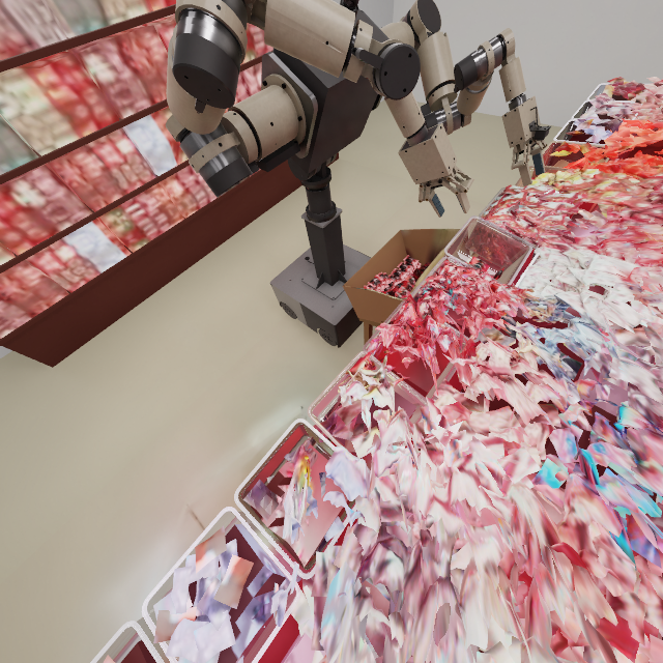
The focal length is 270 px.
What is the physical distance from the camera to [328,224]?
119.3 cm

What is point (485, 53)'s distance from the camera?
0.632 m

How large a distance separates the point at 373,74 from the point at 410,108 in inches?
3.73

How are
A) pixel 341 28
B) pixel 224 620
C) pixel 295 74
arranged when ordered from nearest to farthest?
pixel 341 28 → pixel 224 620 → pixel 295 74

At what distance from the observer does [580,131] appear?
3.406 ft

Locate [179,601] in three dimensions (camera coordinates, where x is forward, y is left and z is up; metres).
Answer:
(0.429, 0.240, -0.427)

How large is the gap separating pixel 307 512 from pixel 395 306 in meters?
0.651

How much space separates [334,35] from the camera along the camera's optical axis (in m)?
0.366

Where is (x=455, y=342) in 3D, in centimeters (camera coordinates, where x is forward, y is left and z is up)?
(56.7, -25.9, -2.3)

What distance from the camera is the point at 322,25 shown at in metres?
0.359

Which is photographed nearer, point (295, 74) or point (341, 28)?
point (341, 28)

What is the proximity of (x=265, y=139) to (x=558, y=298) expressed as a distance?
2.617 ft

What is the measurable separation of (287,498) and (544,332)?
631 mm

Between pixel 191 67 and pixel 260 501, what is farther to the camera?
pixel 260 501

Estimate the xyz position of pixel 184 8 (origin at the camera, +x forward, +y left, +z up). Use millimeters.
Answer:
(324, 175, 386)

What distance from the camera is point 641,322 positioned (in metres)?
0.553

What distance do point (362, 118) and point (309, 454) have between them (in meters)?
1.015

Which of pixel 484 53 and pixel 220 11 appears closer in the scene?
pixel 220 11

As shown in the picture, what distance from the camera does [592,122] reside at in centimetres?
101.4

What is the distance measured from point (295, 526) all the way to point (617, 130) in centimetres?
159.9

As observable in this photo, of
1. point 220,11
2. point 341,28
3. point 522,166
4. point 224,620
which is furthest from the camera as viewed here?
point 522,166

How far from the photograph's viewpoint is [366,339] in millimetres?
1402

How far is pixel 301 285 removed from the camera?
1.540 meters
